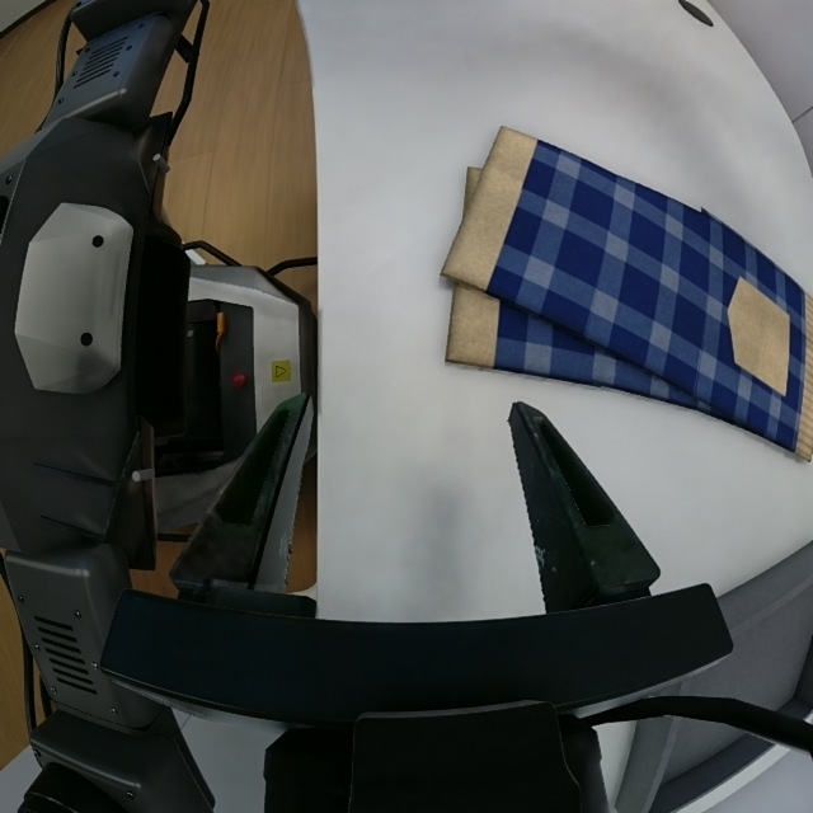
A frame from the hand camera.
Query: teleop check: sideways distance from claw to the blue plaid cloth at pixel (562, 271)?
1. 82mm left
2. 82mm right
Result: 2. 82mm right
Query: teleop check: sideways distance from claw to the spot at pixel (363, 526)?
1. 23mm right
2. 23mm left
Result: 2. 23mm left
Query: teleop check: sideways distance from claw to the spot at pixel (809, 494)?
1. 338mm right
2. 338mm left
Result: 1. 338mm right
Query: teleop check: sideways distance from claw to the spot at pixel (144, 97)?
1. 195mm left
2. 195mm right
Result: 1. 195mm left
